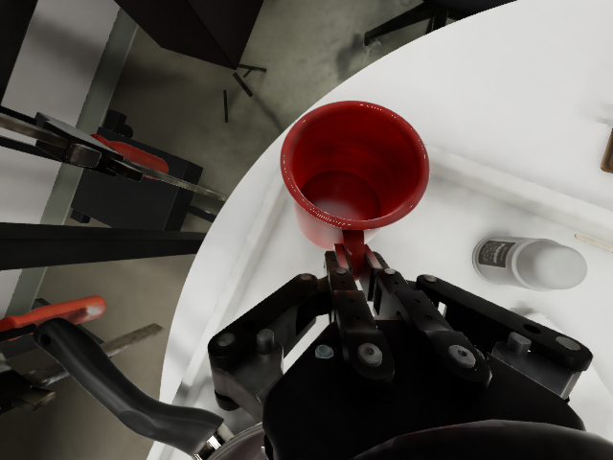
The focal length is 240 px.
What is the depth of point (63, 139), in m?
0.15
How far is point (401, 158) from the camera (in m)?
0.17
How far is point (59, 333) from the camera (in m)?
0.21
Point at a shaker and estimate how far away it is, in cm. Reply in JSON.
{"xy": [496, 267], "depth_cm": 19.0}
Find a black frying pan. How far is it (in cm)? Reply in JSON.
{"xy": [103, 378], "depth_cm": 20.7}
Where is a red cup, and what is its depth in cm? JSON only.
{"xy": [366, 175], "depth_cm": 22.2}
